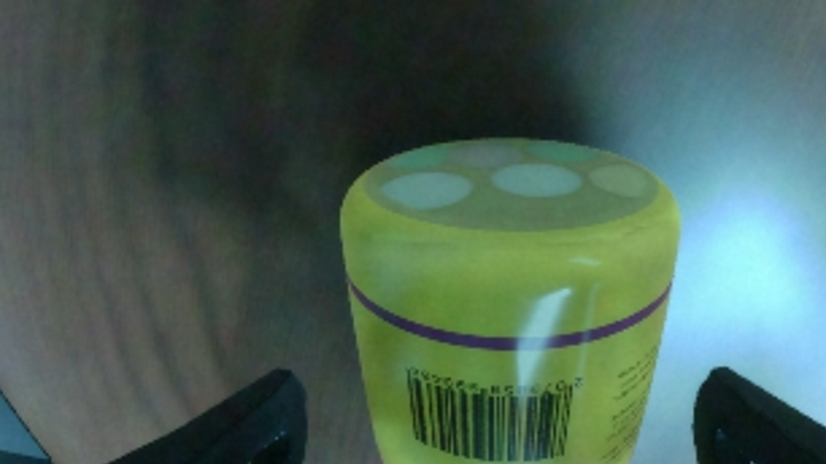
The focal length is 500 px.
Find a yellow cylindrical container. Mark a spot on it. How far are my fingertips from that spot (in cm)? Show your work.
Where the fingertips would meet: pixel (500, 396), depth ≈ 9.7 cm
Yellow cylindrical container: pixel (471, 370), depth ≈ 6.5 cm
Ahead = object depth - fingertip depth = 6.5 - 9.7 = -3.2 cm
Right of the fingertips ≈ -0.5 cm
Down from the fingertips ≈ -1.3 cm
Total distance = √(ahead² + right² + down²) = √((-3.2)² + (-0.5)² + (-1.3)²) = 3.5 cm
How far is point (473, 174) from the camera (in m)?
0.081
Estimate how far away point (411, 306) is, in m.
0.065
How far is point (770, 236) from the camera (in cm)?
11.7
